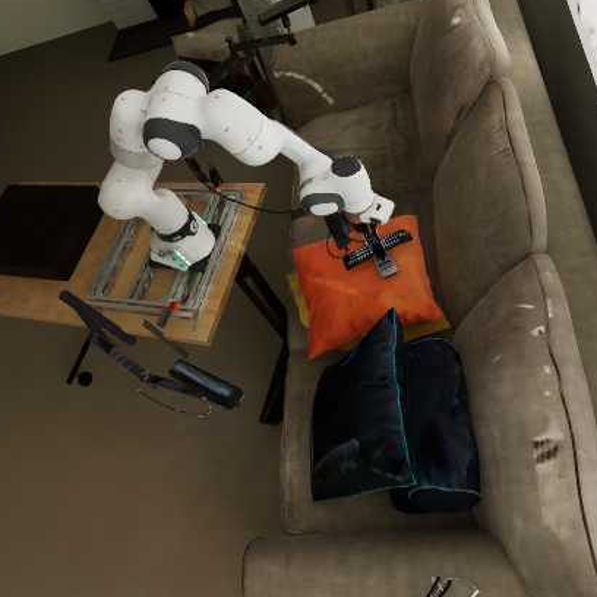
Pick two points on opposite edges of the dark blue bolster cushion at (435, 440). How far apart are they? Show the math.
Actual size: about 40.6 cm
Opposite edges: (435, 338), (435, 511)
Size in the image = 511 - 338 = 173 px
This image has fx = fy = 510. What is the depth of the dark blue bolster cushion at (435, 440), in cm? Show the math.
Distance from the camera = focal length * actual size / size in the image = 510 * 40.6 / 173 = 119.7 cm
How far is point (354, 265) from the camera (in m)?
1.500
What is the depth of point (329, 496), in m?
1.319
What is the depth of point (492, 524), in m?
1.097
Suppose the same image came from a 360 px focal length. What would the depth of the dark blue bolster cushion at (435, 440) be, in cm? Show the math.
Distance from the camera = focal length * actual size / size in the image = 360 * 40.6 / 173 = 84.5 cm
